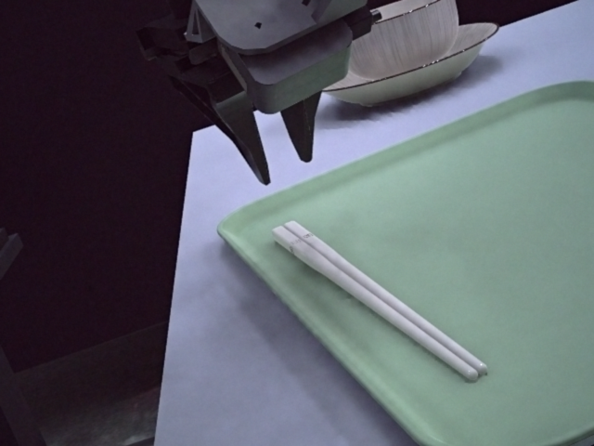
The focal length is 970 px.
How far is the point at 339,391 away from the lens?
372 millimetres

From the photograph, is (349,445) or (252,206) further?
(252,206)

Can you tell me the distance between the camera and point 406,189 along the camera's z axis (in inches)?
22.80

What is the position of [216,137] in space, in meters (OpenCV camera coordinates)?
(-0.080, -0.085, 0.963)

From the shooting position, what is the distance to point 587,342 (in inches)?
13.35

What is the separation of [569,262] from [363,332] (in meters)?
0.091

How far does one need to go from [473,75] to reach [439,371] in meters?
0.528

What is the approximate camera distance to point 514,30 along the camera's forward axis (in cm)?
98.3

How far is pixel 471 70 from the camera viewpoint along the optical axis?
2.840 ft

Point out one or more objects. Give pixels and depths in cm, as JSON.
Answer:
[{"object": "white chopstick", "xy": [403, 324], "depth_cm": 39.1}]

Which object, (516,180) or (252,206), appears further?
(252,206)

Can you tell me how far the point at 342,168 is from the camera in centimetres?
63.7

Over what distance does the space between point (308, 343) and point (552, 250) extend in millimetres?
115

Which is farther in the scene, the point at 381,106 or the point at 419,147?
the point at 381,106

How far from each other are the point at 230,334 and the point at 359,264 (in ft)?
0.245

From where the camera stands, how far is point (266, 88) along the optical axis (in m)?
0.352

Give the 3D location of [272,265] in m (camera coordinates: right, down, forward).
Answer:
(-0.013, 0.023, 0.528)

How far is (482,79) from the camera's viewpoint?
0.814 metres
